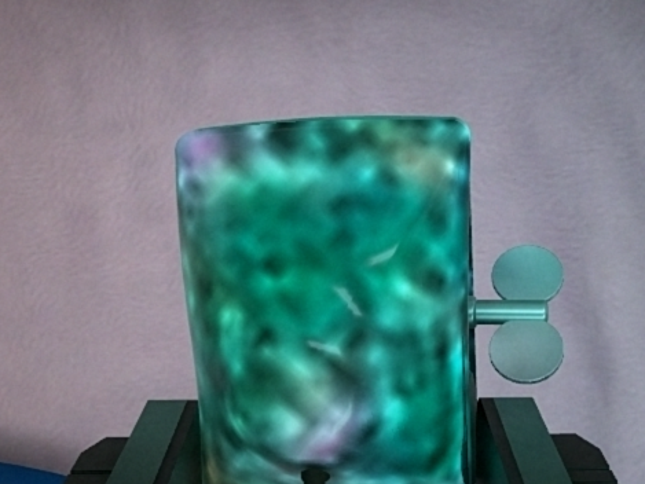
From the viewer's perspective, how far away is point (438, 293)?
13.5 cm

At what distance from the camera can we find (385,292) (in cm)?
13.1

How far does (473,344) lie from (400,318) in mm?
25

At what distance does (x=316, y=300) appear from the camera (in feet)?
0.432

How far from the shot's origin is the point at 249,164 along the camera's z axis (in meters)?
0.138

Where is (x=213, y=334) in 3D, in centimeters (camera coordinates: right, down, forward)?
(-1.3, 1.1, 13.8)

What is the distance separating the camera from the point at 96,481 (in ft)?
0.447

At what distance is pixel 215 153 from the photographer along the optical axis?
0.139 metres

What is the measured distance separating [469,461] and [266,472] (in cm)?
2.5

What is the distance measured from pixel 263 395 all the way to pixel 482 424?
0.031m

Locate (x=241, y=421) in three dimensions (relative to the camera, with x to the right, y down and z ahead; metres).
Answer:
(-0.009, 0.020, 0.134)

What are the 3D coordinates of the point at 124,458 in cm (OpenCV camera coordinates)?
(-2.2, 2.4, 13.2)

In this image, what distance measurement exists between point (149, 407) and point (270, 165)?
0.114 ft

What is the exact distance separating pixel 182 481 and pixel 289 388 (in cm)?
1.7

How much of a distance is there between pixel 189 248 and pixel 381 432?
31 mm

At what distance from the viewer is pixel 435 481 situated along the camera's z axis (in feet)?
0.459

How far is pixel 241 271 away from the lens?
13.4cm

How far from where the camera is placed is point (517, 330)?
141 millimetres
